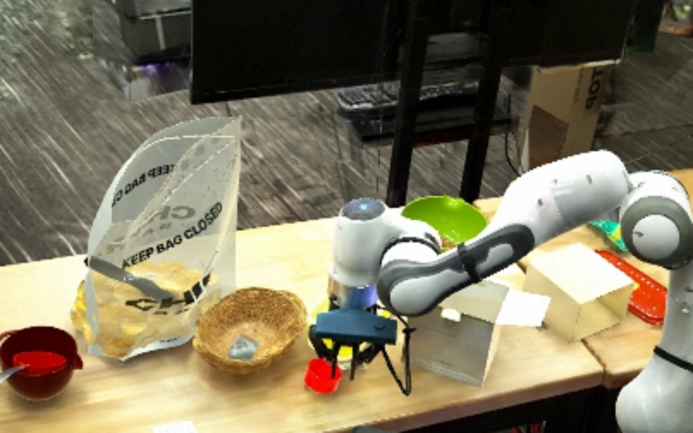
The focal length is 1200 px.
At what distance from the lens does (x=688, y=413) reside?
186.9 centimetres

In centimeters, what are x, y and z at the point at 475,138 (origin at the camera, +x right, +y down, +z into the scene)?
(38.7, -23.5, 359.7)

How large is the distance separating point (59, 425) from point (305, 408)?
412mm

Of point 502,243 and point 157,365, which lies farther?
point 157,365

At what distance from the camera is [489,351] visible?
212.8 cm

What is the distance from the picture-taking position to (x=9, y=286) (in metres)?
2.29

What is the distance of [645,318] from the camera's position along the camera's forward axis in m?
2.37

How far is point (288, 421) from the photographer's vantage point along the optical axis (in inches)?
81.09

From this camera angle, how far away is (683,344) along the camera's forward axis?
185.5 cm

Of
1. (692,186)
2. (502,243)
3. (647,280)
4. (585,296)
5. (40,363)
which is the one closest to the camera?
(502,243)

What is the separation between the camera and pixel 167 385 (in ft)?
6.90

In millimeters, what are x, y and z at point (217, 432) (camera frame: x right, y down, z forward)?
(-215, 360, 2024)

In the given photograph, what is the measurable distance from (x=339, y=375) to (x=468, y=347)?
9.21 inches

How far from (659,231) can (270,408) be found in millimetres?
742

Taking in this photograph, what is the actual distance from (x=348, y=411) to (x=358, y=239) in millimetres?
349

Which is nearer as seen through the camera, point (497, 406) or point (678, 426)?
point (678, 426)

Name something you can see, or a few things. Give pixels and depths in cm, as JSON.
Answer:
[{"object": "red mixing bowl", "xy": [43, 335], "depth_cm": 207.8}, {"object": "wicker basket", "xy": [262, 332], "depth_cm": 220.3}, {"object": "translucent plastic bag", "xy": [141, 243], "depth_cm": 200.3}, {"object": "cream box", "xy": [570, 270], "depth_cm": 232.8}]

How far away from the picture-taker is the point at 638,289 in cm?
244.4
